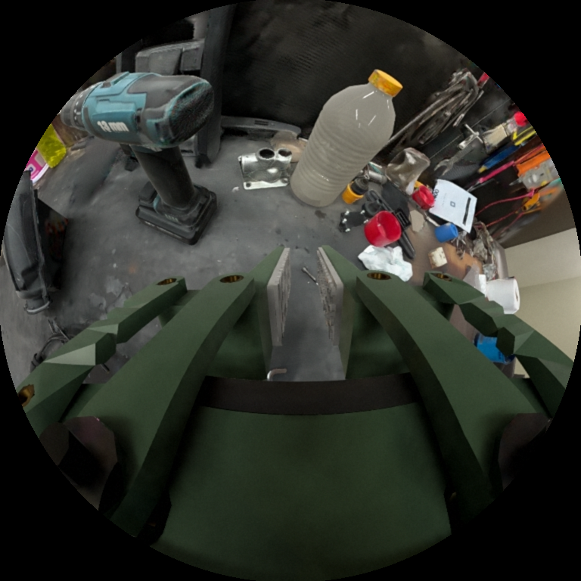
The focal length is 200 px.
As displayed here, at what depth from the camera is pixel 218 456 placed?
0.013 metres

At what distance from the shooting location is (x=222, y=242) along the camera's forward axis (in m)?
0.251

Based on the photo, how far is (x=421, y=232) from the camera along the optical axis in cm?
35.9

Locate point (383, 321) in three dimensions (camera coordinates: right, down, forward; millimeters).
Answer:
(16, 5, 31)

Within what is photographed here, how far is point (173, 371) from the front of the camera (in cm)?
1.8

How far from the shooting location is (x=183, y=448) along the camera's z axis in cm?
1.3

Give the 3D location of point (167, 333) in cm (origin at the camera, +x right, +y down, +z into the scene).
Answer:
(-1.8, 0.6, 2.5)

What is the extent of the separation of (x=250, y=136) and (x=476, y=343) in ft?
2.350

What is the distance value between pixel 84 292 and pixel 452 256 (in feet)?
2.430

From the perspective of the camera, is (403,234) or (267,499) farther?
(403,234)

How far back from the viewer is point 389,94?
0.343 ft

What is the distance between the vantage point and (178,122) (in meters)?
0.071

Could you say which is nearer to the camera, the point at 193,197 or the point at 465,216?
the point at 193,197

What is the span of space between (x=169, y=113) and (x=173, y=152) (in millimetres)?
70

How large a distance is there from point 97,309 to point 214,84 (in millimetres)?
337

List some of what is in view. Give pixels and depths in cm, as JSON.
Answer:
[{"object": "blue cap", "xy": [442, 235], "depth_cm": 35.5}, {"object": "translucent bottle", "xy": [342, 141], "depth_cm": 15.9}, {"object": "black cover plate", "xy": [355, 219], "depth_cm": 30.6}, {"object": "teal cordless drill", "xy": [147, 135], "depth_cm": 7.3}, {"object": "red round lid", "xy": [419, 198], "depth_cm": 34.6}, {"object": "white printed sheet", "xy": [455, 200], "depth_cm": 33.6}]

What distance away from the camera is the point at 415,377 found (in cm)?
1.9

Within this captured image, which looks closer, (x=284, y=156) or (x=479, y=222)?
(x=284, y=156)
